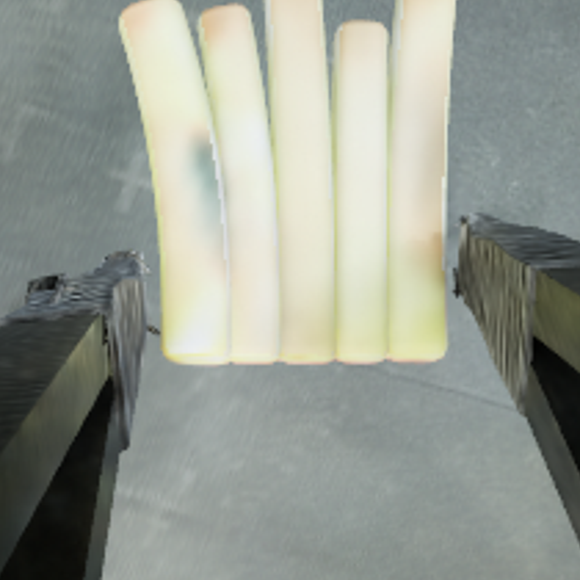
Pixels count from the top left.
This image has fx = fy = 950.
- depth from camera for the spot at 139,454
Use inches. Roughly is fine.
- 12 in.
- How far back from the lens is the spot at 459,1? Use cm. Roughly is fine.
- 29 cm.
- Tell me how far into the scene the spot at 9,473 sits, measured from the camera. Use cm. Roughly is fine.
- 8 cm.
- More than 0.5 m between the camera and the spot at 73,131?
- No.
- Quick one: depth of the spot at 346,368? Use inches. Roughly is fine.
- 12 in.
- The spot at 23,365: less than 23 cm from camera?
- Yes.
